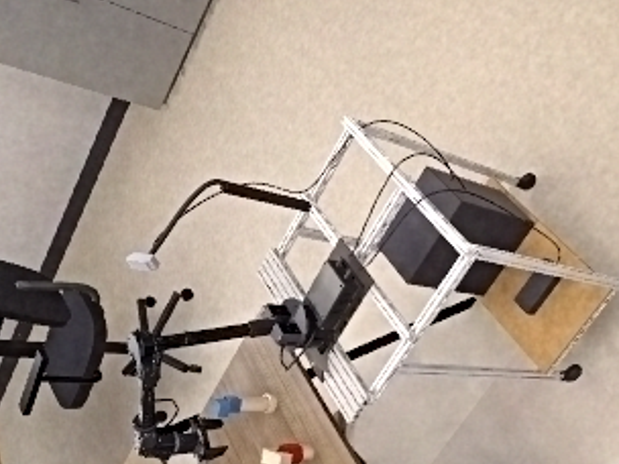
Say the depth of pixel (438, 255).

5.7 ft

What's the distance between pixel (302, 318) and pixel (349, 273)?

0.4 ft

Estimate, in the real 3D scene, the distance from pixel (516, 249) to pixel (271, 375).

2.3 ft

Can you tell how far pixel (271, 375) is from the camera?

5.6 ft

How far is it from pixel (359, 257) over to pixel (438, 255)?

0.9 ft

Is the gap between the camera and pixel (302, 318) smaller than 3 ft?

no

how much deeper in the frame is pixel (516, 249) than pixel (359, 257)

1.0 ft

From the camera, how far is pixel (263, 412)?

5.5 ft

